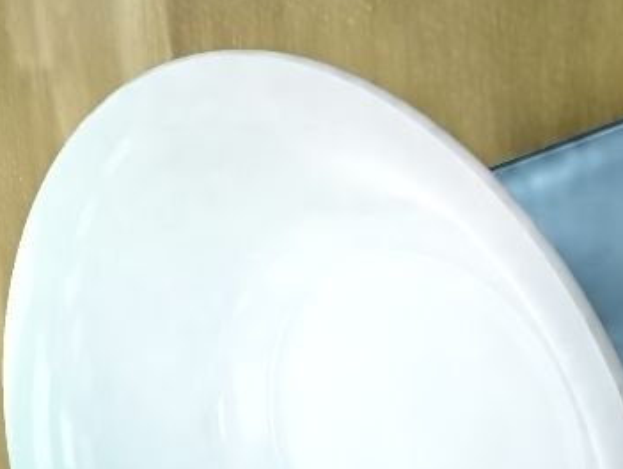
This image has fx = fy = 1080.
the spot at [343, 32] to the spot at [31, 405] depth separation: 6.2 centimetres
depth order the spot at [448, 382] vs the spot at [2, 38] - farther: the spot at [2, 38]
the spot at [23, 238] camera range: 22.4 centimetres
